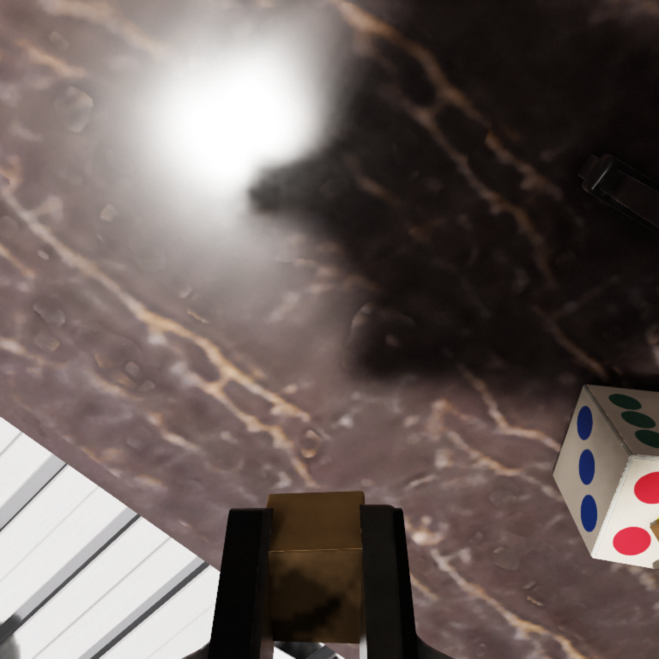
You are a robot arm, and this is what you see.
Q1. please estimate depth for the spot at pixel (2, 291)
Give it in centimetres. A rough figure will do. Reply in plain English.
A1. The depth is 29 centimeters.

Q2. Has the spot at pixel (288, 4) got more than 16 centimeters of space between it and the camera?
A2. yep

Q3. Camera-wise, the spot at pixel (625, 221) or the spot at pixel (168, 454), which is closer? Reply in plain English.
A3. Pretty sure it's the spot at pixel (625, 221).

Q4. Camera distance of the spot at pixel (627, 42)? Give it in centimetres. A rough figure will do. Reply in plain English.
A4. 25 centimeters from the camera.

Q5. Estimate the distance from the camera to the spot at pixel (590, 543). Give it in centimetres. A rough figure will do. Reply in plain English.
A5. It's roughly 28 centimeters from the lens.

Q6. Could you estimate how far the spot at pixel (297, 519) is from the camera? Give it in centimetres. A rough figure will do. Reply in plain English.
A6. The camera is 11 centimeters from the spot at pixel (297, 519).

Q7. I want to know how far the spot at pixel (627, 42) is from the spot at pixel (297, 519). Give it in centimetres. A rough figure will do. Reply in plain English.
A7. About 22 centimeters, straight-line.

